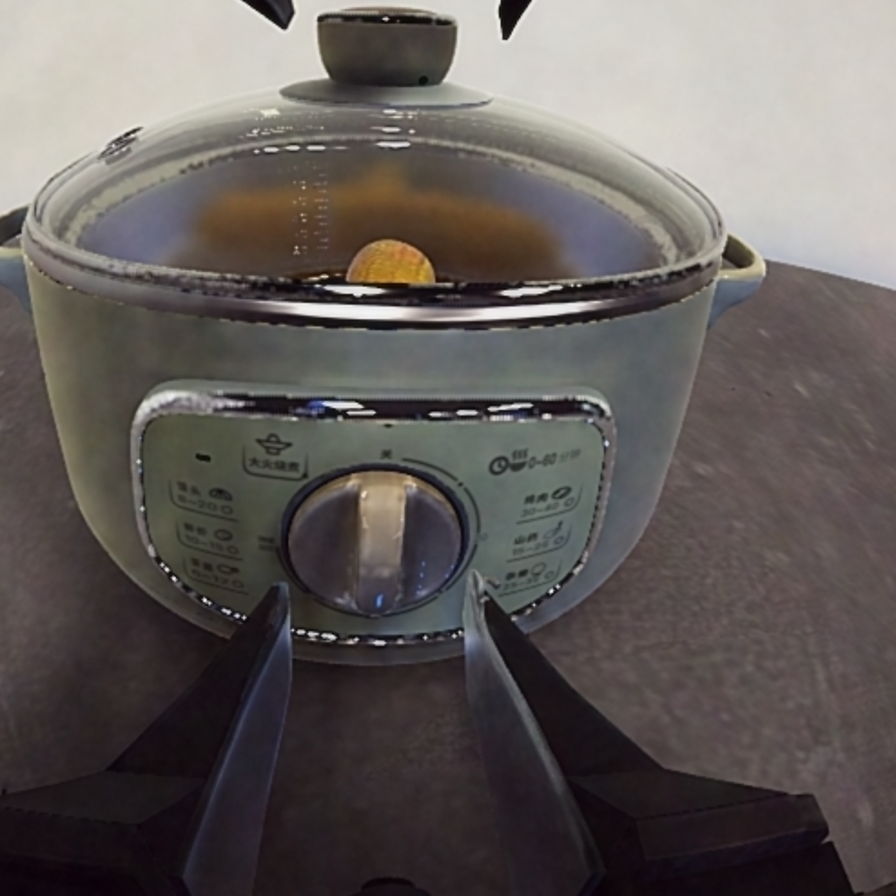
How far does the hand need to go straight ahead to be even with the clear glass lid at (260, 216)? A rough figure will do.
0.04 m

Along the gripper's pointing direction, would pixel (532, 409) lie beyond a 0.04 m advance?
no

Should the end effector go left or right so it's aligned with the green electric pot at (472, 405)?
right

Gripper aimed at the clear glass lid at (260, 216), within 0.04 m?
no

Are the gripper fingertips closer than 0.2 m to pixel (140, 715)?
yes

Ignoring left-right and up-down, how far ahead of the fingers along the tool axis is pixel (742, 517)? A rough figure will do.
0.13 m

